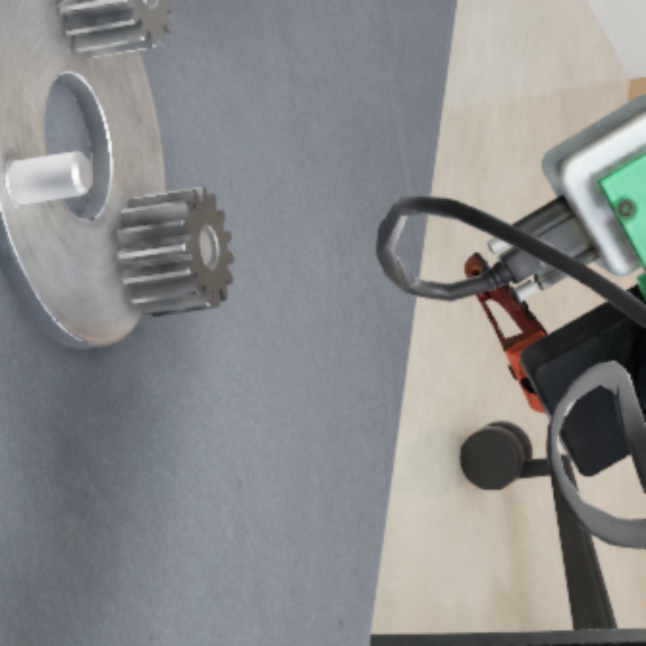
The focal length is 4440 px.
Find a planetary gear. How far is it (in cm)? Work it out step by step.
Position in the image: (162, 242)
Edges: (167, 193), (183, 312)
Apparent size = √((183 − 167)² + (312 − 193)²) = 120 px
Real size ≈ 4.1 cm
Depth = focal length × real size / apparent size = 4440 × 4.1 / 120 = 151.7 cm
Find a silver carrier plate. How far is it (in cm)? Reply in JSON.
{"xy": [54, 282], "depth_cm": 148.4}
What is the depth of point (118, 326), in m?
1.525
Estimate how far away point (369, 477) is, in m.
1.734
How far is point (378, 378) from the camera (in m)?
1.755
